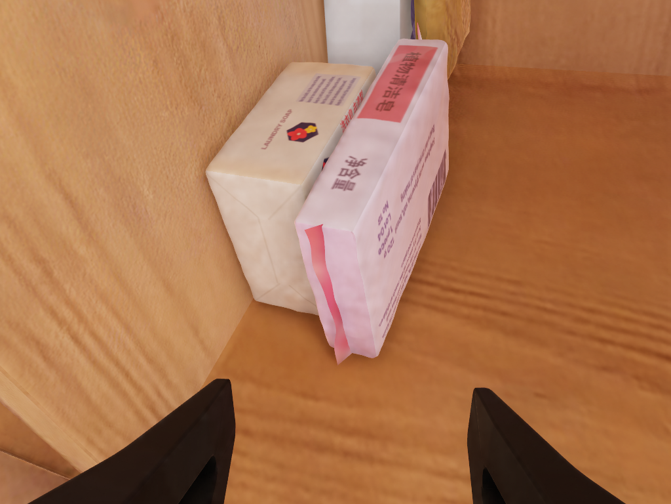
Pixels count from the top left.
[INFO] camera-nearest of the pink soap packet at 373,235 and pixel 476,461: pixel 476,461
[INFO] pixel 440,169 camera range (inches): 10
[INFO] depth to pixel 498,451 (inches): 4
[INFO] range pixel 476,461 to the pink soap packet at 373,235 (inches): 3
